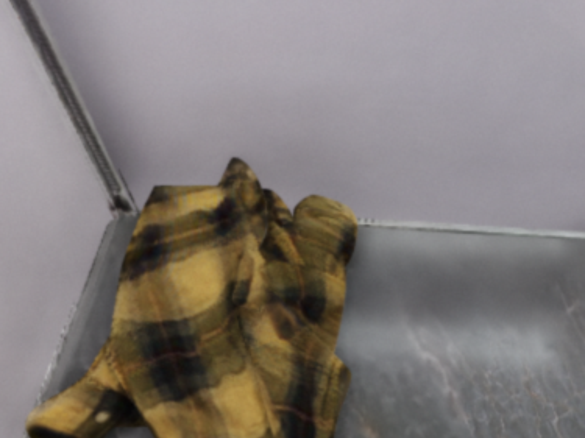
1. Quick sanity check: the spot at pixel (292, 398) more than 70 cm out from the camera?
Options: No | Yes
No
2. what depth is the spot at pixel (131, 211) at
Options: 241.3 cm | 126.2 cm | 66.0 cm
66.0 cm
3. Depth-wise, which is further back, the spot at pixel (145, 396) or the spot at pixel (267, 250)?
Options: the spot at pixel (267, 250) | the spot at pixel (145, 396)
the spot at pixel (267, 250)
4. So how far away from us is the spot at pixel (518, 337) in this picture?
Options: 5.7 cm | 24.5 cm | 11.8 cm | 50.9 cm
50.9 cm
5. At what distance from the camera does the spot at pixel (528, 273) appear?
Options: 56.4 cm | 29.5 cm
56.4 cm
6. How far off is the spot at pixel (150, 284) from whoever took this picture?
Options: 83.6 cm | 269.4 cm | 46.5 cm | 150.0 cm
46.5 cm
